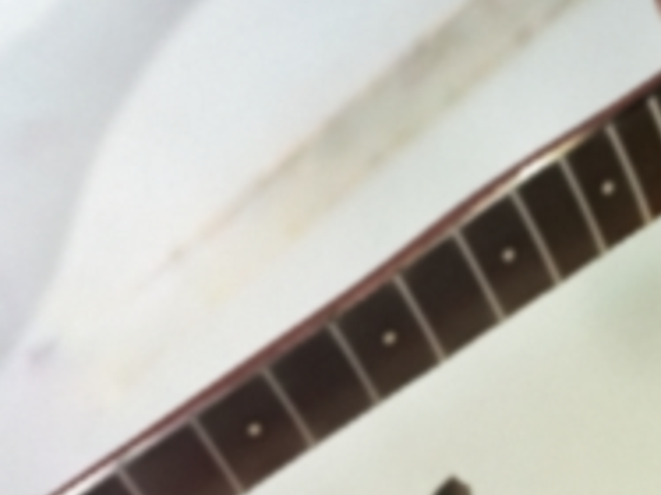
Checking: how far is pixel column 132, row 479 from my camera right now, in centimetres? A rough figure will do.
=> Approx. 63 centimetres
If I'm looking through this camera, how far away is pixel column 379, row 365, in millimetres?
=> Approx. 647 millimetres
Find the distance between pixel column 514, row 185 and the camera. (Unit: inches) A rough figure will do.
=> Approx. 25 inches
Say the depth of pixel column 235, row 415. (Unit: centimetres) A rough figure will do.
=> Approx. 63 centimetres
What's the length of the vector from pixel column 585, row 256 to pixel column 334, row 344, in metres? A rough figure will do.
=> Approx. 0.10 metres
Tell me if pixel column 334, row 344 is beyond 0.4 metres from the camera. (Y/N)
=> Y
